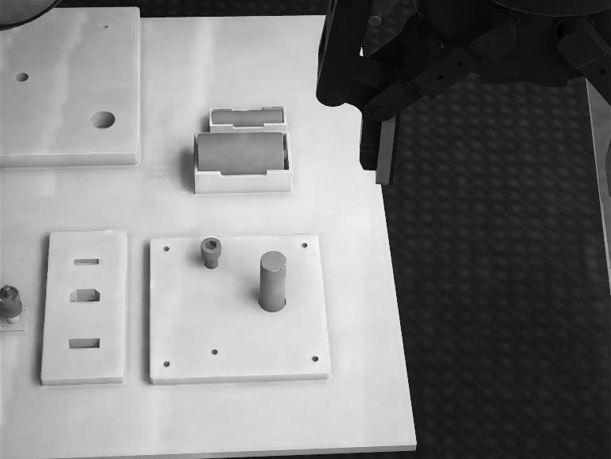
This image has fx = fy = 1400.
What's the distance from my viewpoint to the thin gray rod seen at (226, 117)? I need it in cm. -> approximately 97.7 centimetres
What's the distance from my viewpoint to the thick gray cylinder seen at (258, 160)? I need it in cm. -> approximately 93.6 centimetres
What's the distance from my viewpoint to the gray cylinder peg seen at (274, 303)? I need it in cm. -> approximately 87.1 centimetres
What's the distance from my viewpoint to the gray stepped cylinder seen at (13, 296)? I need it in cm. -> approximately 85.6 centimetres
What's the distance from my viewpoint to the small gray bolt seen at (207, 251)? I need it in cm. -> approximately 88.2 centimetres
